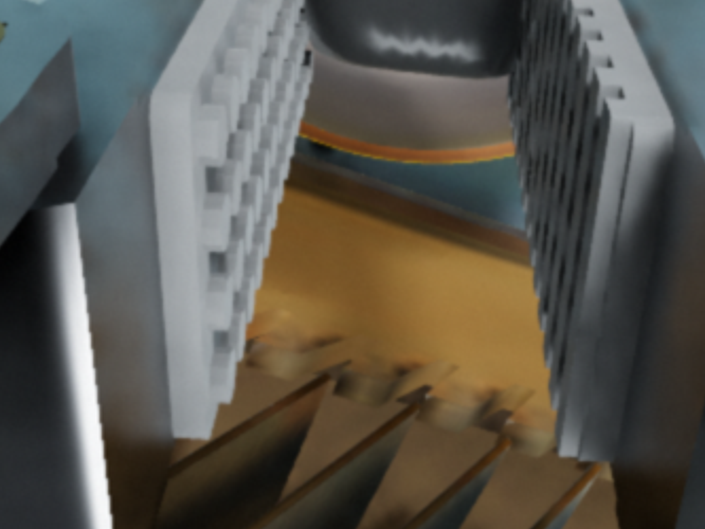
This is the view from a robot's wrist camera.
I want the one farther from the camera, the point at [333, 39] or the point at [559, 303]. Answer: the point at [333, 39]
Please estimate how far the point at [559, 303] lies from the point at [521, 449]. Use centimetres. Round it. Answer: approx. 11 cm
distance from the point at [638, 1] to the point at [236, 487]? Use centimetres. Round it. Answer: approx. 11 cm
